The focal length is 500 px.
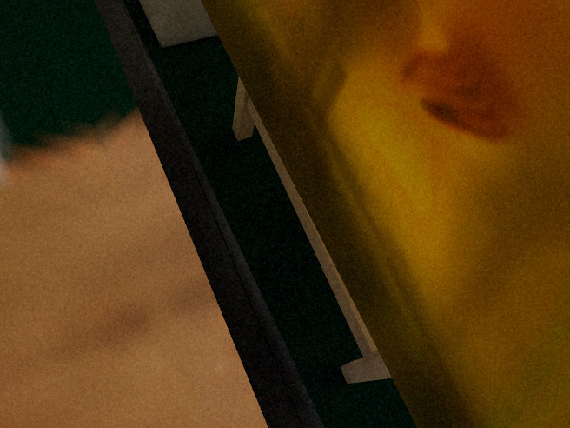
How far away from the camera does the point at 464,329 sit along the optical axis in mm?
399

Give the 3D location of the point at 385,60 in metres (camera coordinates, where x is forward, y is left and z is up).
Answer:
(0.366, -0.073, 0.112)

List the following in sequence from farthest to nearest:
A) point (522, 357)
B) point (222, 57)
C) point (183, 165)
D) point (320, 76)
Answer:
1. point (222, 57)
2. point (183, 165)
3. point (320, 76)
4. point (522, 357)

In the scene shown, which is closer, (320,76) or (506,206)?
(506,206)

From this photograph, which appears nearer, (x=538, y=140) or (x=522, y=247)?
(x=538, y=140)

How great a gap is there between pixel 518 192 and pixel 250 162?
1.01 metres

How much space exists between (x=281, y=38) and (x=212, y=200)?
0.74 meters

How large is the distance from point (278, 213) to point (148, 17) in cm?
63.1

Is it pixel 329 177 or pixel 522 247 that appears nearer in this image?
pixel 522 247

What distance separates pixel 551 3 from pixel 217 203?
3.398 feet

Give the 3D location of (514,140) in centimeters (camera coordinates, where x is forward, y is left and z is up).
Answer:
(28.1, -13.0, 4.1)

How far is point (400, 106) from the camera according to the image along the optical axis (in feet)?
1.21

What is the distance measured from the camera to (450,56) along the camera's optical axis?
0.30 meters

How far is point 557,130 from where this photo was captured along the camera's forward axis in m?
0.25

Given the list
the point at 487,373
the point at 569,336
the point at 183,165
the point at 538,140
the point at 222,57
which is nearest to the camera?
the point at 538,140

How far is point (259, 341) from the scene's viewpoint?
1.12m

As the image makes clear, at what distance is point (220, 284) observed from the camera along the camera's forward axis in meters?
1.16

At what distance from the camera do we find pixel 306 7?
0.45 metres

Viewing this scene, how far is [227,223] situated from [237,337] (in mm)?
274

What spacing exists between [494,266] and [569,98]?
0.436 ft

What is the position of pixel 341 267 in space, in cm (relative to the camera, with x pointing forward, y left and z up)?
(59.8, -6.9, -6.5)

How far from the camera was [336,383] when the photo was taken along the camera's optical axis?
1113 mm

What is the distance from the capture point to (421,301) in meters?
0.45
